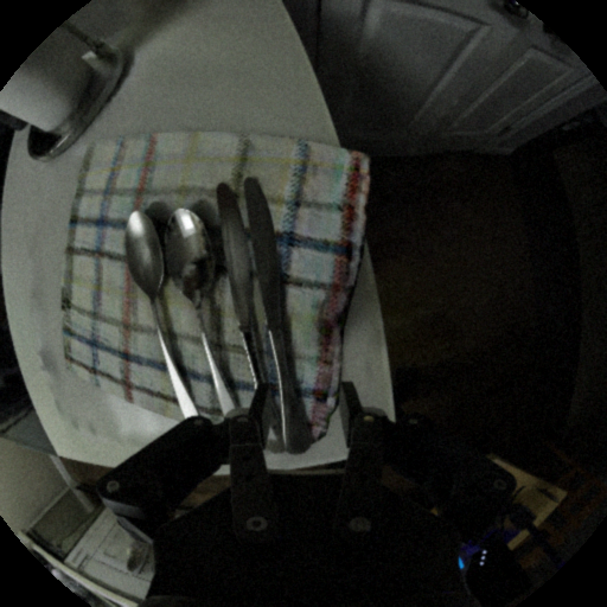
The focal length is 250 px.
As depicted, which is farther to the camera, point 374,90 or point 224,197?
point 374,90

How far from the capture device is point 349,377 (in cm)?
19.0

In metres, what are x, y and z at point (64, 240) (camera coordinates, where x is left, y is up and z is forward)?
(0.249, 0.066, 0.177)

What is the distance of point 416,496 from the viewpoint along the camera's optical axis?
124.4 centimetres

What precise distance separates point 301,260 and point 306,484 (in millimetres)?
141

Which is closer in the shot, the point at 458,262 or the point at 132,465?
the point at 132,465

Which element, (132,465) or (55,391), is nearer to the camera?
(132,465)

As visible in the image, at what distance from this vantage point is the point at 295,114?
16.7 cm

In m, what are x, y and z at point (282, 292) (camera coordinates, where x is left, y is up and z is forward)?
(0.015, 0.008, 0.180)

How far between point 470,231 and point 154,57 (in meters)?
1.362

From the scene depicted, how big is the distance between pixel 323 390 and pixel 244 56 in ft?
1.033

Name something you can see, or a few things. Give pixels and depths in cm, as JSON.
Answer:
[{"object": "knife", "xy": [237, 236], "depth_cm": 17.4}, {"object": "spoon", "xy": [196, 278], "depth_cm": 17.7}, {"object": "door", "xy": [458, 125], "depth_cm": 69.2}, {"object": "paper towel holder", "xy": [77, 128], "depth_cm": 15.0}]

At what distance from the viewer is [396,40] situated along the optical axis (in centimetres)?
31.9

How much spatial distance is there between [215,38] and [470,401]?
1.679 meters

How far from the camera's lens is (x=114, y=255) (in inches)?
6.95

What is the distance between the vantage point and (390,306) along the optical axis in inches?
43.49

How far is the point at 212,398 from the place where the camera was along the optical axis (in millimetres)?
189

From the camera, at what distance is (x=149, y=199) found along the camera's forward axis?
0.565 feet
